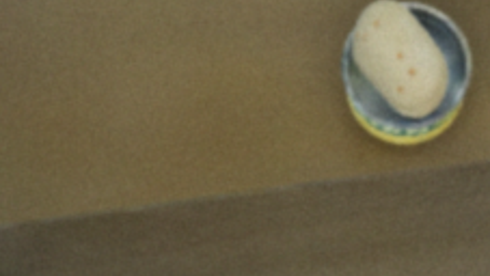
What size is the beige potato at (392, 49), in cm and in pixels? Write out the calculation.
Real size: about 5.8 cm
Edges: (360, 14), (440, 102)
Apparent size = sqrt((440 - 360)^2 + (102 - 14)^2) = 119 px
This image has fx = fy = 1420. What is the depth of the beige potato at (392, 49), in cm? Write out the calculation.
Depth = focal length * real size / apparent size = 1420 * 5.8 / 119 = 69.2 cm
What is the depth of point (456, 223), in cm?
88.8
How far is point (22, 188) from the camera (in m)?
0.757
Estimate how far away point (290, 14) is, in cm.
78.3
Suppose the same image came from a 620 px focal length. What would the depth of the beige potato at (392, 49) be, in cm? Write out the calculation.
Depth = focal length * real size / apparent size = 620 * 5.8 / 119 = 30.2 cm
